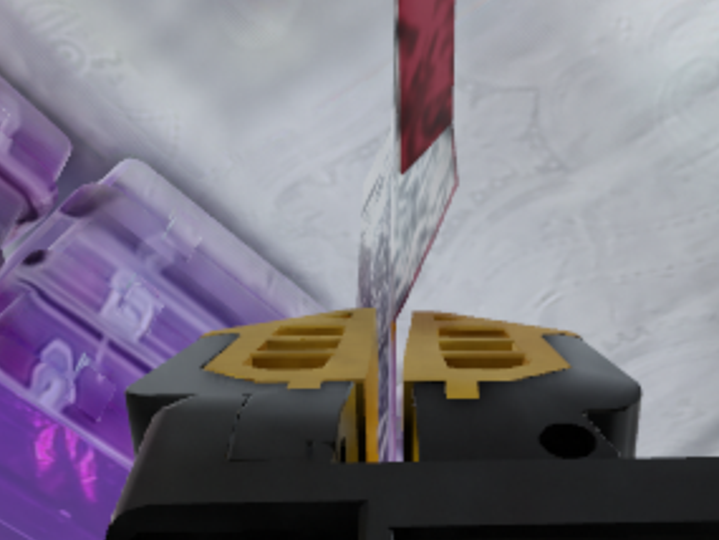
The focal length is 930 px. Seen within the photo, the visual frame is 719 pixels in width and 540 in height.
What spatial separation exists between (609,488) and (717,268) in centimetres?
31.7

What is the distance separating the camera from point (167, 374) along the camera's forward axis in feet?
0.37

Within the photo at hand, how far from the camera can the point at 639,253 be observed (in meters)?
0.38

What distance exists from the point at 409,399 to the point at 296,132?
0.28 metres

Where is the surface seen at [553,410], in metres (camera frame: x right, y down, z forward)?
(0.021, 0.015, 0.100)

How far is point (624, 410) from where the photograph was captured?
0.10 meters

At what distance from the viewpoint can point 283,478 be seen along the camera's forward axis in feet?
0.28

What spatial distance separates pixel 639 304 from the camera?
39.3cm

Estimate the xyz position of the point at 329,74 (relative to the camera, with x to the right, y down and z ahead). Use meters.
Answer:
(-0.011, -0.075, 0.351)

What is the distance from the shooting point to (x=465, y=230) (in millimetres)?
387

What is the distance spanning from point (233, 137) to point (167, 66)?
38mm

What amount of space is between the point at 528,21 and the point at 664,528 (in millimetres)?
267

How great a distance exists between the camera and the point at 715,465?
0.272ft

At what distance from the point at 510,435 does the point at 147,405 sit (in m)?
0.04

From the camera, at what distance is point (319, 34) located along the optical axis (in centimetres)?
34.1

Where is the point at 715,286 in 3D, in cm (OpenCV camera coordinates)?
(14.8, 0.7, 37.8)

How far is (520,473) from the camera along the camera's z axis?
8.3 cm
